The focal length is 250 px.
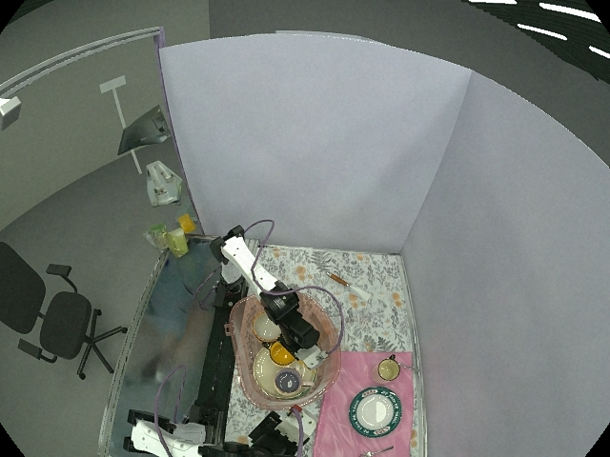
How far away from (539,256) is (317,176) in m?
0.80

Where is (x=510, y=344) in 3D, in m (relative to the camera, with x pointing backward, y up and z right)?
(-0.412, -0.281, 0.498)

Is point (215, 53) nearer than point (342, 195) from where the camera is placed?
Yes

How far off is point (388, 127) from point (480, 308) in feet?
2.17

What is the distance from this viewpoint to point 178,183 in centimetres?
119.2

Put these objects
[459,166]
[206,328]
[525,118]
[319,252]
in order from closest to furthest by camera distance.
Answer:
[525,118] → [459,166] → [206,328] → [319,252]

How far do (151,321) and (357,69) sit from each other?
4.125 feet

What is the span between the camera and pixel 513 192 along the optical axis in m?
0.47

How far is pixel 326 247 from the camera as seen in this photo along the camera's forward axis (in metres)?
1.28

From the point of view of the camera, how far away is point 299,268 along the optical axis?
3.754ft

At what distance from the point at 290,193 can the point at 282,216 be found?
0.14 metres

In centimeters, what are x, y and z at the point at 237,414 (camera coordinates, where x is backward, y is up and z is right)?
(-68.6, -65.8, -23.7)

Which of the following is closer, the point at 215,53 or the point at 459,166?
the point at 215,53

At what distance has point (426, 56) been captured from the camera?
1.916 feet

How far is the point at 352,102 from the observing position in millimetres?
736

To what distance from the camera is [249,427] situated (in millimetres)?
658

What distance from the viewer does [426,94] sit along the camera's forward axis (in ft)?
2.23
